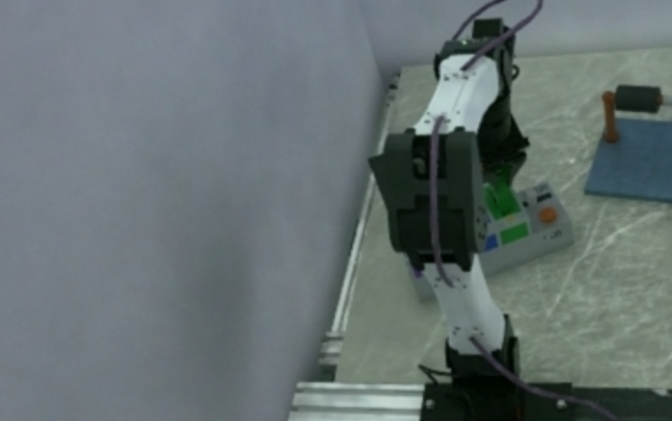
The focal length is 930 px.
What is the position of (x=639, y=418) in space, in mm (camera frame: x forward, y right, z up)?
(1158, 389, -267)

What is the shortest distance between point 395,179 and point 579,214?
58.4 cm

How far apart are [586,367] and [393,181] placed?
477 millimetres

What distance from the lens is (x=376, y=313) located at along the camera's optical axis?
1404 mm

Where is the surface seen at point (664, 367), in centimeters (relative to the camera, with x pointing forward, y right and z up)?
(120.1, 43.6, -20.9)

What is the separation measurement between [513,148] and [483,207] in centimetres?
30.8

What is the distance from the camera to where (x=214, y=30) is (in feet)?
3.83

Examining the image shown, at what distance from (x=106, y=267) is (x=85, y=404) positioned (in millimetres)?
132

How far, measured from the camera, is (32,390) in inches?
31.77

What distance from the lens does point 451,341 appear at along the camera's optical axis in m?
1.10

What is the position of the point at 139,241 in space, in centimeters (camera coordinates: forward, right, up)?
(97.8, -20.2, -3.2)

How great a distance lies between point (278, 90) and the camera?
1345 mm

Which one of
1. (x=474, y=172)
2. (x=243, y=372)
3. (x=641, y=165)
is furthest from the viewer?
(x=641, y=165)

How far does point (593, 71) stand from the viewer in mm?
1642

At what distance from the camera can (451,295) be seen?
1.01 m

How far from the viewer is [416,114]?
66.67 inches

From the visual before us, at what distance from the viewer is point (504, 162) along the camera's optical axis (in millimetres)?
1240

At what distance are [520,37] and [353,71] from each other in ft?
1.02

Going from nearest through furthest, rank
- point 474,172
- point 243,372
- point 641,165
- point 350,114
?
point 474,172
point 243,372
point 641,165
point 350,114

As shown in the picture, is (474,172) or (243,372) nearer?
(474,172)

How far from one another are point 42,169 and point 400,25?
3.337 feet

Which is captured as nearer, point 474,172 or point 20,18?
point 20,18

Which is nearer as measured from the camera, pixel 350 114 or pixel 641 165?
pixel 641 165
